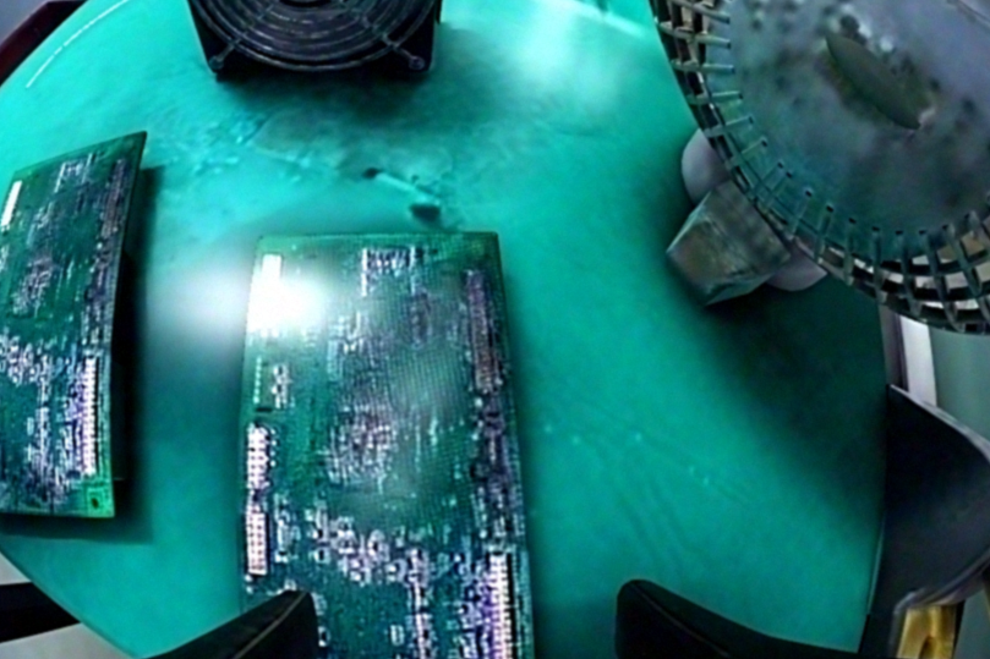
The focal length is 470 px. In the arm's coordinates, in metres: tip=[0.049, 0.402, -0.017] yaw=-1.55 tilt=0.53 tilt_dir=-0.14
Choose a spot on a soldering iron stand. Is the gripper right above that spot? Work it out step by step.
Soldering iron stand: pixel (929, 511)
Spot straight below the gripper: (444, 575)
Gap right in the image ≈ 0.212 m
Gap up in the image ≈ -0.016 m, ignoring height (the point only appears above the landing spot because of the viewpoint)
Image right, in the arm's axes = (cos(yaw), sin(yaw)) = (cos(-1.55), sin(-1.55)) = (0.021, -1.000)
Image up, in the arm's axes = (-sin(yaw), cos(yaw)) = (1.000, 0.021)
Move = gap right × image right + gap up × image up = 0.212 × (0.021, -1.000) + (-0.016) × (1.000, 0.021) = (-0.012, -0.212) m
Goal = tip + move = (0.049, 0.402) + (-0.012, -0.212) = (0.037, 0.190) m
Length of the move = √((-0.012)² + (-0.212)²) = 0.212 m
Lined up (within 0.02 m)? 0.212 ≥ 0.02, so no
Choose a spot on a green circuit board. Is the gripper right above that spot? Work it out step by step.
Green circuit board: pixel (61, 235)
Spot straight below the gripper: (444, 575)
Gap right in the image ≈ -0.163 m
Gap up in the image ≈ 0.110 m
Image right, in the arm's axes = (cos(yaw), sin(yaw)) = (cos(-1.55), sin(-1.55)) = (0.021, -1.000)
Image up, in the arm's axes = (-sin(yaw), cos(yaw)) = (1.000, 0.021)
Move = gap right × image right + gap up × image up = -0.163 × (0.021, -1.000) + 0.110 × (1.000, 0.021) = (0.107, 0.165) m
Goal = tip + move = (0.049, 0.402) + (0.107, 0.165) = (0.156, 0.567) m
Length of the move = √(0.107² + 0.165²) = 0.197 m
Lined up (within 0.02 m)? 0.197 ≥ 0.02, so no
